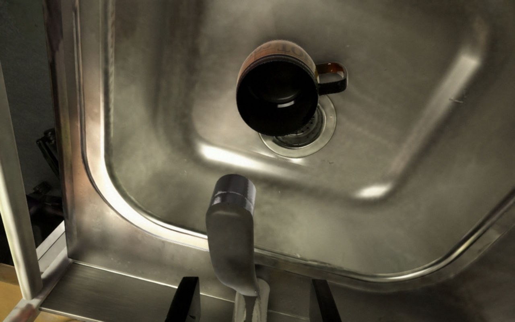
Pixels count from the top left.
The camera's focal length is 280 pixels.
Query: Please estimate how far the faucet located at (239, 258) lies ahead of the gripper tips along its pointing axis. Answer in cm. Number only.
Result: 2.3
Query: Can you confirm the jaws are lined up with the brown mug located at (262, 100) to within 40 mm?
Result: No
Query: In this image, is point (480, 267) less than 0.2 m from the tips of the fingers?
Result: No
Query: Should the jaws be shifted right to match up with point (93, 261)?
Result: No
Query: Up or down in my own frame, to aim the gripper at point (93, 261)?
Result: down
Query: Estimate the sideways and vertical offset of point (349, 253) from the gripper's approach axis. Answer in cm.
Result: right 12.6, down 12.4
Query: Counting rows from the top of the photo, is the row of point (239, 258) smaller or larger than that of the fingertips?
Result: Smaller
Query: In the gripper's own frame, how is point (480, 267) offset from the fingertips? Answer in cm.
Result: right 27.0, down 11.6, forward 18.6
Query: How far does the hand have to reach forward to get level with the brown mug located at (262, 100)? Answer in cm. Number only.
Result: 29.0
